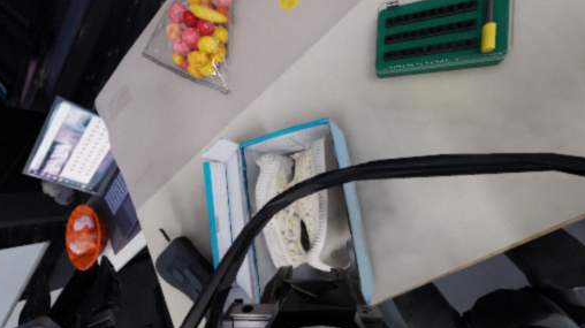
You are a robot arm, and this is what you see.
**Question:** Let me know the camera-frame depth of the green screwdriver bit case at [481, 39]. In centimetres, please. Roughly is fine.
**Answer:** 25 centimeters.

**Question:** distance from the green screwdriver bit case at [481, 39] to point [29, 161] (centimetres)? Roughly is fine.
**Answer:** 125 centimeters.

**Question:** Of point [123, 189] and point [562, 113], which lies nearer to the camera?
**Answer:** Point [562, 113].

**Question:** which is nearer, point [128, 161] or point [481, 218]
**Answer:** Point [481, 218].

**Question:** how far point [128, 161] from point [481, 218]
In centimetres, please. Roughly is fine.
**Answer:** 76 centimeters.

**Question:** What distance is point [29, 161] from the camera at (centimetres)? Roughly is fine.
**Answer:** 79 centimeters.

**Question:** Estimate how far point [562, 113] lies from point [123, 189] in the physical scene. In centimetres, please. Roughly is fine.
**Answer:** 114 centimeters.

